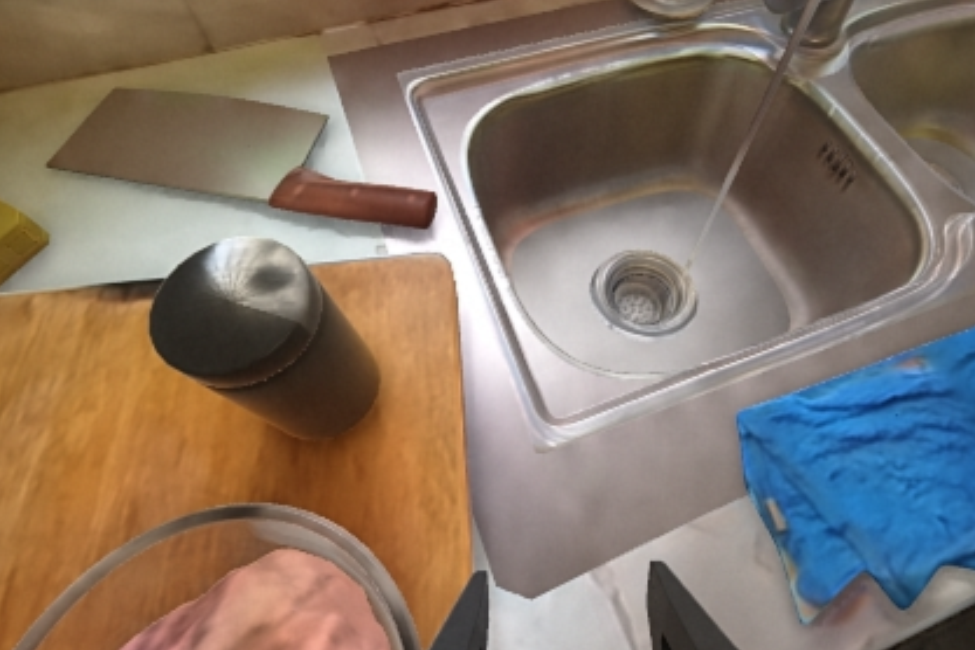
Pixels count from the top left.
* **pre-approach TCP alignment for the black cylindrical container seen at (202, 314):** 132 mm to the left and 34 mm up.
* **the spot at (302, 613) target offset from the jaw tips:** 100 mm to the left, 82 mm down and 58 mm forward.
* **hand-cam up/down offset from the tool axis to the spot at (457, 101):** 108 mm up.
* **the spot at (457, 101) horizontal side vs hand:** Left.
* **lateral gap from the fingertips to the spot at (513, 370):** 23 mm to the left.
* **the black cylindrical container seen at (202, 314) offset from the gripper tips along pointing direction:** 88 mm.
